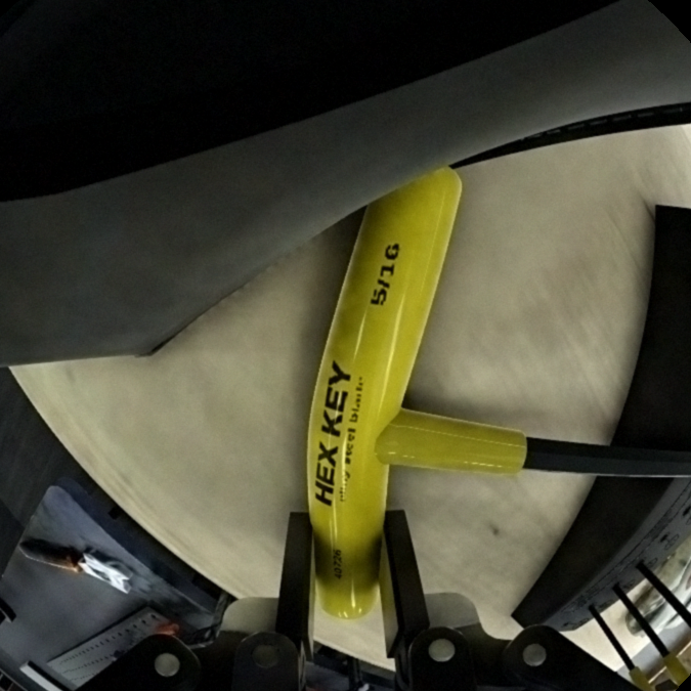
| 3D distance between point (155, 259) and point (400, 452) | 0.06 meters |
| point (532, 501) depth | 0.10 meters |
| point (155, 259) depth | 0.03 meters |
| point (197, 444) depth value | 0.09 meters |
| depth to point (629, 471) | 0.06 meters |
